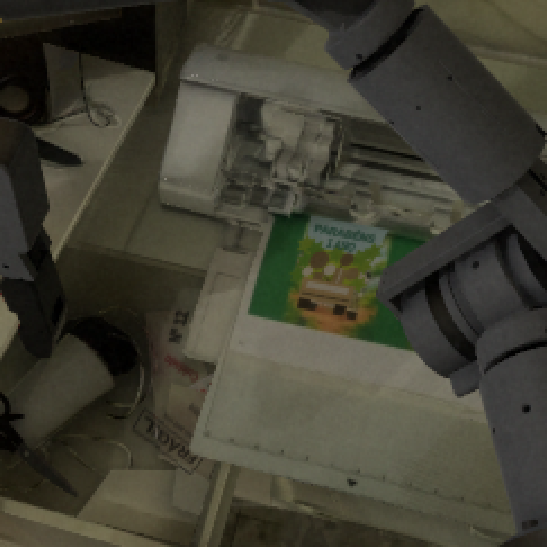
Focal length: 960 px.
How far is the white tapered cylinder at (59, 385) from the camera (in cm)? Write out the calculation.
Real size: about 12.6 cm
Endpoints: (11, 426), (96, 355)
Size in pixels = sqrt((96 - 11)^2 + (426 - 355)^2) = 111 px
Distance from the camera = focal length * real size / size in pixels = 960 * 12.6 / 111 = 109.0 cm
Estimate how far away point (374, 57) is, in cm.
62.9
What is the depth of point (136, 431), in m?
1.155
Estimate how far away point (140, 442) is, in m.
1.147
